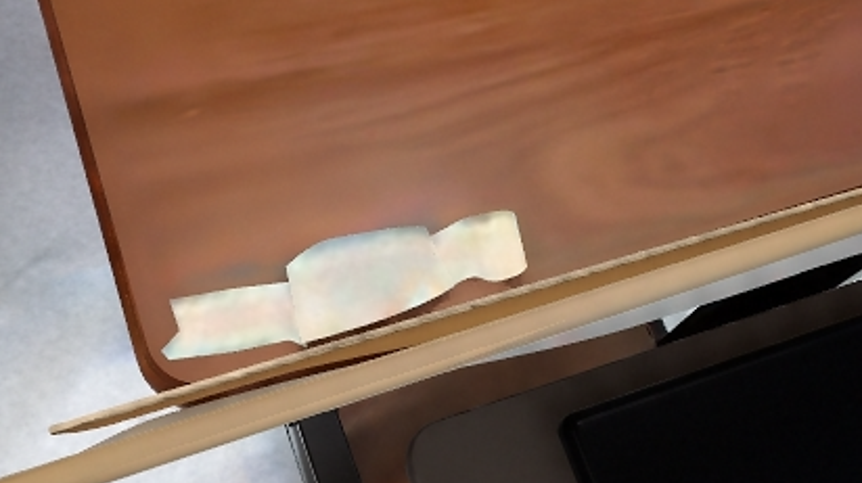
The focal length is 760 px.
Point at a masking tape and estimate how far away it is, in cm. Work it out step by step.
Pixel: (208, 323)
Opposite edges: (167, 343), (516, 225)
Size in the image = √((516 − 167)² + (343 − 225)²) = 368 px
Physical size ≈ 11.5 cm
Depth = focal length × physical size / size in the image = 760 × 11.5 / 368 = 23.8 cm
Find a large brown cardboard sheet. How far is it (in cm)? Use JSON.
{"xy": [758, 264], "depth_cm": 8.9}
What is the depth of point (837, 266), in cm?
68.9
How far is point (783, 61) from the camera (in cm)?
31.2
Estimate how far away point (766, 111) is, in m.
0.301
